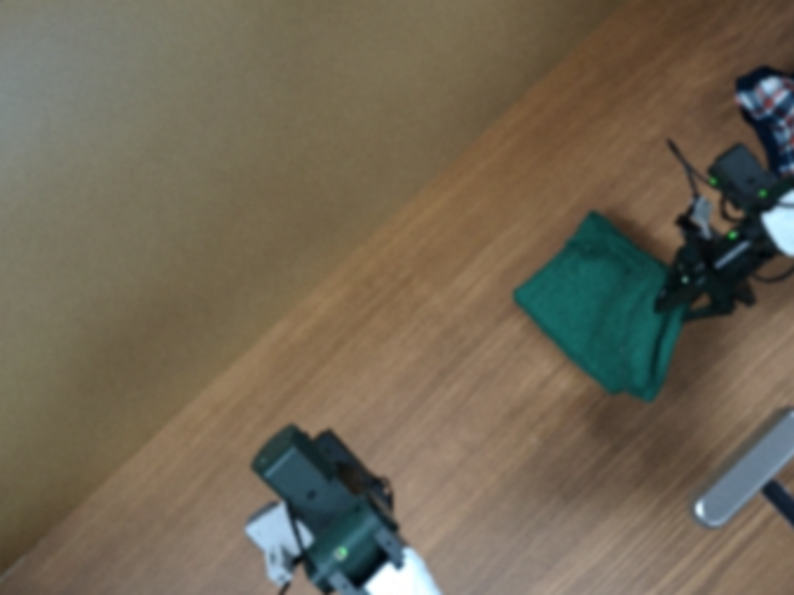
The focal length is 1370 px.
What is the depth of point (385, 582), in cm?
117.7
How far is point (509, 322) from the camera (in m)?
1.808
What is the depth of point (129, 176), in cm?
146.4
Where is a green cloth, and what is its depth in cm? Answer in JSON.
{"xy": [633, 347], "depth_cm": 163.8}
